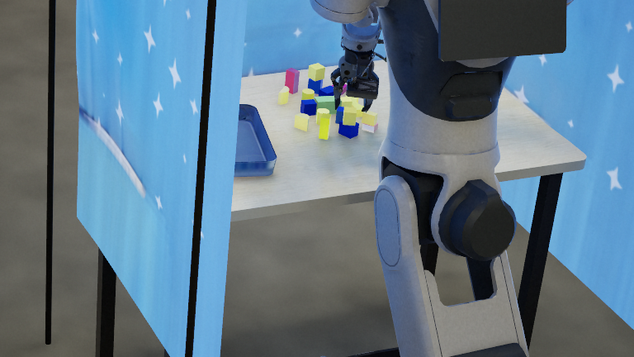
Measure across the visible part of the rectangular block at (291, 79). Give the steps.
Physical size ≈ 5.9 cm
Edge pixels: (290, 93), (293, 68)
Size in pixels = √((293 - 290)² + (93 - 68)²) = 25 px
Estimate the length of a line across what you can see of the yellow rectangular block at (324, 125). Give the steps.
Physical size ≈ 5.6 cm
Edge pixels: (323, 138), (326, 114)
Size in pixels = √((326 - 323)² + (138 - 114)²) = 24 px
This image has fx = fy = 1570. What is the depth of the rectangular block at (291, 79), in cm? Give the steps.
Depth = focal length × physical size / size in pixels = 1570 × 5.9 / 25 = 370.5 cm
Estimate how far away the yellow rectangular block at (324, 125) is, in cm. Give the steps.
Depth = focal length × physical size / size in pixels = 1570 × 5.6 / 24 = 366.3 cm
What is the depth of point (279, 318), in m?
4.202
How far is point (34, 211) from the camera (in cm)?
456.4
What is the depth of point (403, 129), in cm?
308.7
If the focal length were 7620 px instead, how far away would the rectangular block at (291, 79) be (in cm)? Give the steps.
Depth = focal length × physical size / size in pixels = 7620 × 5.9 / 25 = 1798.3 cm
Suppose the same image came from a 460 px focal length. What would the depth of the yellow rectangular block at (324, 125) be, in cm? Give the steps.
Depth = focal length × physical size / size in pixels = 460 × 5.6 / 24 = 107.3 cm
